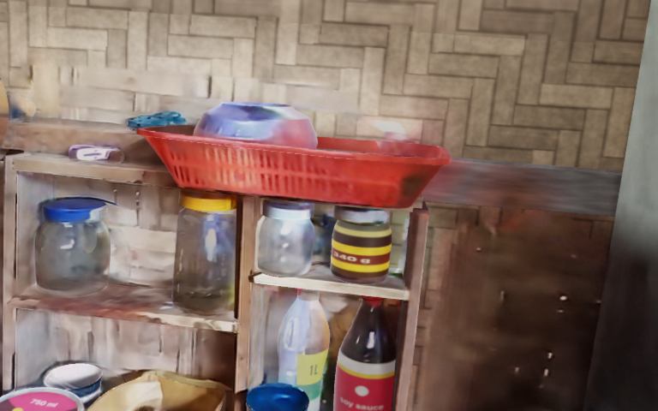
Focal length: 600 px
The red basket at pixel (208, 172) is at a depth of 63.5 cm.
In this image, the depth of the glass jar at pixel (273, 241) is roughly 70.7 cm.
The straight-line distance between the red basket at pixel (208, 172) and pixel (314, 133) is 12.5 cm.
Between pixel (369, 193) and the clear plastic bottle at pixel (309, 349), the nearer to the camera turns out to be pixel (369, 193).
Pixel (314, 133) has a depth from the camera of 66.9 cm.
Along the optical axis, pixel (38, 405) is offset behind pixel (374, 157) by 17.3 cm.
